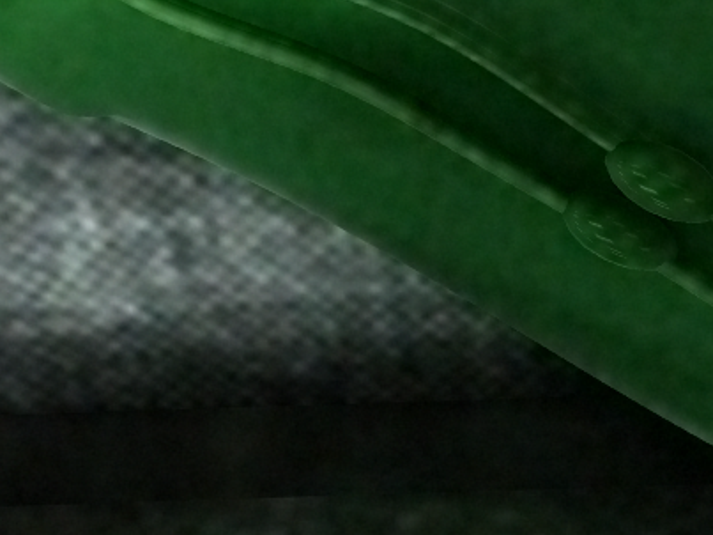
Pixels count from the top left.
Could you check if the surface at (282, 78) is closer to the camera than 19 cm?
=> yes
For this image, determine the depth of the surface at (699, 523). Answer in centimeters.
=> Somewhere near 11.6 cm.
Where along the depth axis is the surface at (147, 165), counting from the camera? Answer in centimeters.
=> It's 11.0 cm away.
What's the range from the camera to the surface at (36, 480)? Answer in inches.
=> The depth is 4.9 in.
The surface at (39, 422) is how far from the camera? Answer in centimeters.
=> That's 12.5 cm.
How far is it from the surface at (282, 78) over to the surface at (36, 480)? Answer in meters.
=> Roughly 0.050 m.
